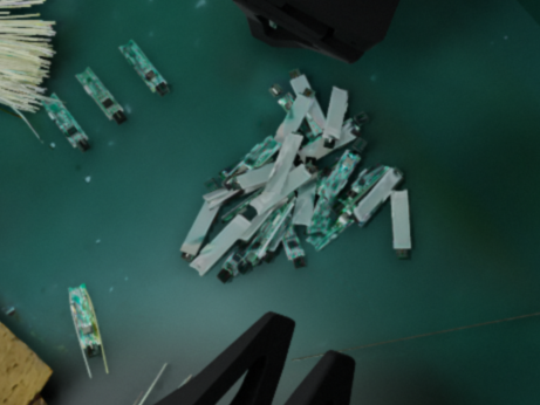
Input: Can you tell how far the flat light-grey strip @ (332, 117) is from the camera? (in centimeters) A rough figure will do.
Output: Approximately 59 cm
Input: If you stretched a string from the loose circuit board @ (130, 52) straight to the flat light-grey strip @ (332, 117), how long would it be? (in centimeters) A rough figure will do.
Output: Approximately 11 cm
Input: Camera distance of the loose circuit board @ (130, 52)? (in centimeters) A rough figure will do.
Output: Approximately 61 cm
